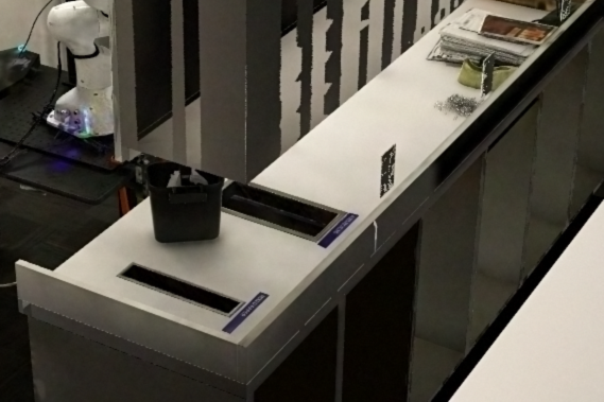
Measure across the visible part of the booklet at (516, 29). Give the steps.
Physical size ≈ 20.8 cm
Edge pixels: (483, 23), (550, 36)
Apparent size = √((550 − 483)² + (36 − 23)²) = 68 px
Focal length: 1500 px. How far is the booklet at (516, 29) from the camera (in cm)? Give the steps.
Distance from the camera = focal length × physical size / apparent size = 1500 × 20.8 / 68 = 458.8 cm
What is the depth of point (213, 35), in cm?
285.6
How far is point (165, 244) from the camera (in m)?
3.695
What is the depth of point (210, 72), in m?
2.899
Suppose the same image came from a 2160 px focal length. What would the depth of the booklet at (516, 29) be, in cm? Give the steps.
Distance from the camera = focal length × physical size / apparent size = 2160 × 20.8 / 68 = 660.7 cm
